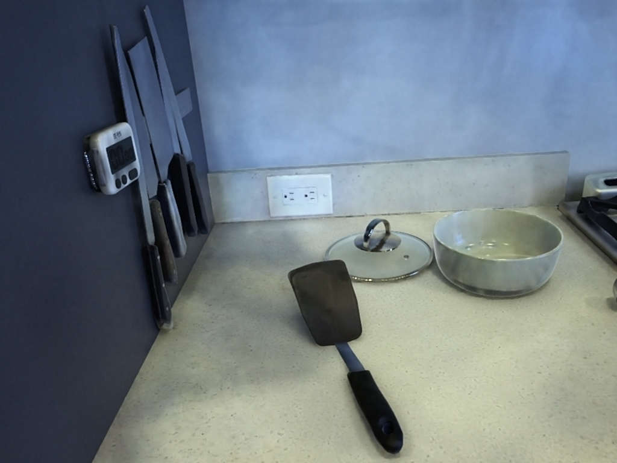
Prompt: What's the depth to the glass pot lid seen at (379, 260)? Measure in centimetres. Format: JSON
Response: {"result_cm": 81.4}

Prompt: What's the depth to the kitchen timer seen at (110, 172)? Measure in centimetres. Format: JSON
Response: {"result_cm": 53.2}

Prompt: What's the depth to the grey bowl seen at (513, 237)? Measure in centimetres. Format: JSON
Response: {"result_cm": 83.7}

Prompt: What's the depth to the cleaver seen at (142, 50)? Measure in centimetres. Format: JSON
Response: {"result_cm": 65.9}

Prompt: What's the depth to the black spatula seen at (320, 298)? Measure in centimetres. Format: JSON
Response: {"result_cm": 69.2}

